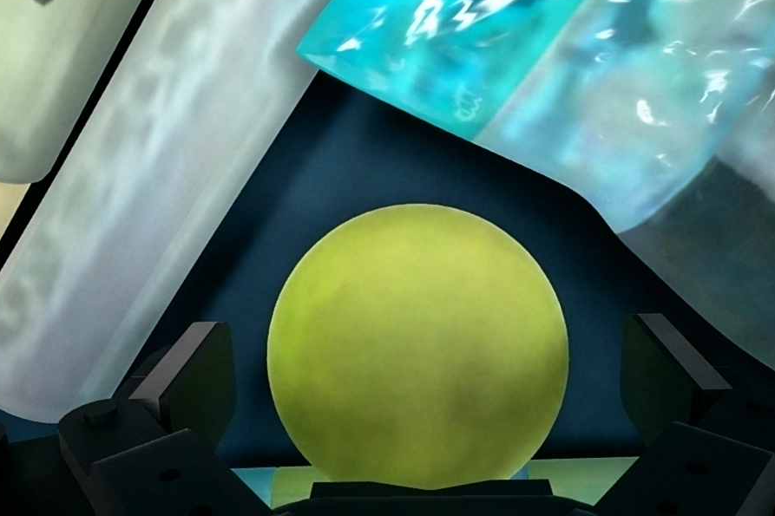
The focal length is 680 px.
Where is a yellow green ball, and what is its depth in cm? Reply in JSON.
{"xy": [386, 395], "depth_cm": 12.2}
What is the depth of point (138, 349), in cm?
17.1
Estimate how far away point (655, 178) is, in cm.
13.1
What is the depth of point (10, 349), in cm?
15.4
